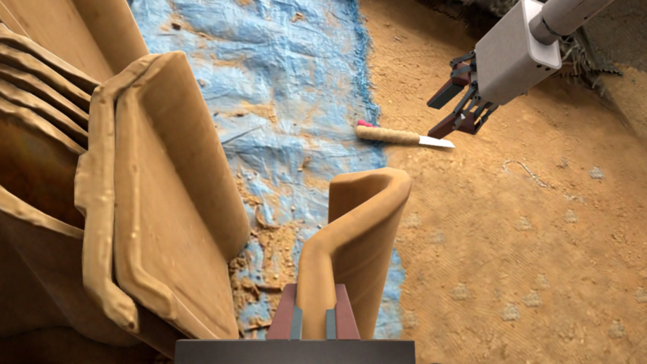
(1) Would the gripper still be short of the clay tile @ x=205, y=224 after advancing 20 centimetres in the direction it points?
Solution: yep
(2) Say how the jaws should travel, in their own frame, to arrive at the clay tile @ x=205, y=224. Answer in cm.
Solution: 12.0 centimetres left, 5.2 centimetres down and 30.8 centimetres forward
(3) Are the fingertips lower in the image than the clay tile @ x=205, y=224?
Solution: yep
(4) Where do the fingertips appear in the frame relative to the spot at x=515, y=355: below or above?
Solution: above
